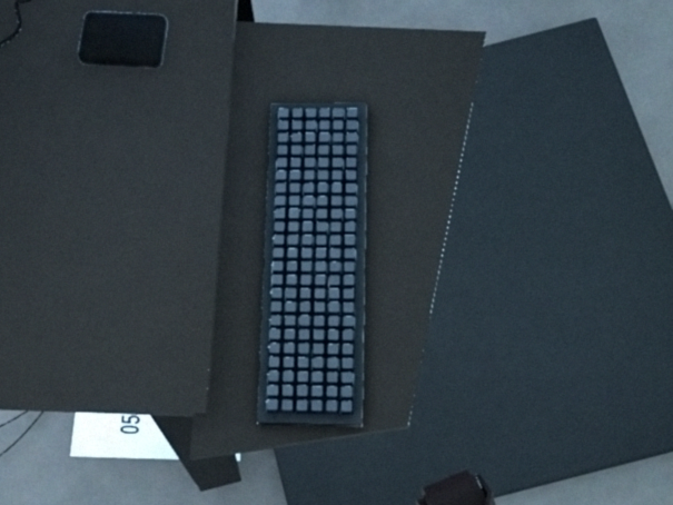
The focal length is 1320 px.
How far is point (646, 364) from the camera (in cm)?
258.5
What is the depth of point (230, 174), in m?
1.841
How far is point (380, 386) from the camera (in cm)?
171.4
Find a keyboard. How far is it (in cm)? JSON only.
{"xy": [327, 355], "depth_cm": 171.1}
